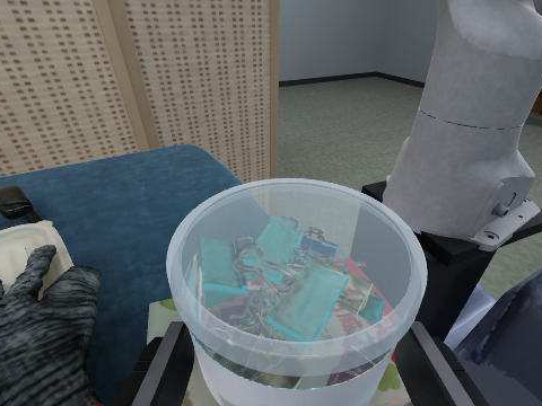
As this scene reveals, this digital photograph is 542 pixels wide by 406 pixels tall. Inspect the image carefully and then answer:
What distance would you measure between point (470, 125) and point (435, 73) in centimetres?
6.9

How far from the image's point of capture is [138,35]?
0.82 metres

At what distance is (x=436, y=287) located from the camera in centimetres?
40.3

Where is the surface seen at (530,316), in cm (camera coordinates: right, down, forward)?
(26.8, 11.7, 30.0)

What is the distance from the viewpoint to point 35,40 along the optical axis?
711 millimetres

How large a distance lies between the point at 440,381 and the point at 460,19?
332 mm

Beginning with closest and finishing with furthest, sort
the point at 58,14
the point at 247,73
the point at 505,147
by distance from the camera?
the point at 505,147 < the point at 58,14 < the point at 247,73

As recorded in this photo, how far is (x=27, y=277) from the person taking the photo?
0.738 ft

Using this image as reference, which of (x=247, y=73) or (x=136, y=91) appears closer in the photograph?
(x=136, y=91)

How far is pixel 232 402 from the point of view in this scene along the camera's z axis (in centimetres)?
11.4

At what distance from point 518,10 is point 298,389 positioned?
0.37 meters

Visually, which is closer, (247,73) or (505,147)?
(505,147)

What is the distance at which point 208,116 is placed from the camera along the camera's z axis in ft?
3.34

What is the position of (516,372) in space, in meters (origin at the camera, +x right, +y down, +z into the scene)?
(0.279, 0.192, 0.329)

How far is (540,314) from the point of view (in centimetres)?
29.1

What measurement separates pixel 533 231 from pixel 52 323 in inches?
21.19

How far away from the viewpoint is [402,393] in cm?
14.5
